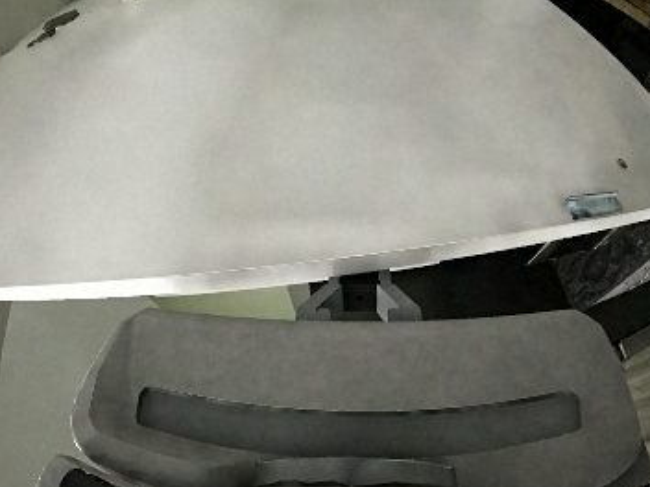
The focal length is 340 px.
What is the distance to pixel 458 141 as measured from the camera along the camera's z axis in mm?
171

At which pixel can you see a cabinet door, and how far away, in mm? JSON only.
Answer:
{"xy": [445, 102], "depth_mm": 188}

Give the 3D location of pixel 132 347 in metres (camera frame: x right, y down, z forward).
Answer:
(-0.075, 0.041, 0.111)

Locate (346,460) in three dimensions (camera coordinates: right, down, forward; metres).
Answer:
(0.003, 0.050, 0.066)

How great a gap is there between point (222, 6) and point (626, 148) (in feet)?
1.29

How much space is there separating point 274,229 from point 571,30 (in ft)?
1.46

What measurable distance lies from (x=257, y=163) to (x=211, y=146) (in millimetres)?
31

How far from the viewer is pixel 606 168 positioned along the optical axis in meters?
0.16

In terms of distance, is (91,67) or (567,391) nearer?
(567,391)

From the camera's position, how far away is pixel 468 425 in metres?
0.08

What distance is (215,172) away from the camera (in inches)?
6.39

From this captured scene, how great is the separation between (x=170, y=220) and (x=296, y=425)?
0.355 ft

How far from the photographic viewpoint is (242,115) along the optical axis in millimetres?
183

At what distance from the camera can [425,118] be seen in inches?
7.08

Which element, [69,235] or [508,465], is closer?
[508,465]

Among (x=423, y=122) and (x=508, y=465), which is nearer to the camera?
(x=508, y=465)

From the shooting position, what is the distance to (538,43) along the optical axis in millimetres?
245

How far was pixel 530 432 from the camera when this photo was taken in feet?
0.25
